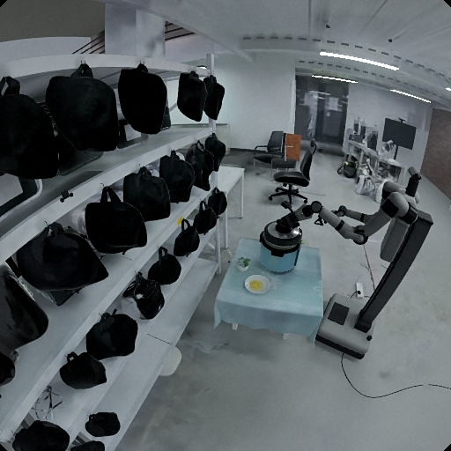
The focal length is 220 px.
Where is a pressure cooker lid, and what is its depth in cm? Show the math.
Position in the image: (277, 235)
Edge pixels: (263, 232), (302, 232)
Span in pixels = 302 - 263 = 39 px
Real span: about 23.4 cm
Depth = focal length * real span / span in pixels = 220 * 23.4 / 39 = 132.0 cm
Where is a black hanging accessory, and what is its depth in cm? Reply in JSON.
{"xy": [79, 103], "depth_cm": 42.3}
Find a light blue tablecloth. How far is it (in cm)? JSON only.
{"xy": [272, 306], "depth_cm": 112.7}
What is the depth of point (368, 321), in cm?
129.5
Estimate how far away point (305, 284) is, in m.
1.247
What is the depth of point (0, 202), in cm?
39.7
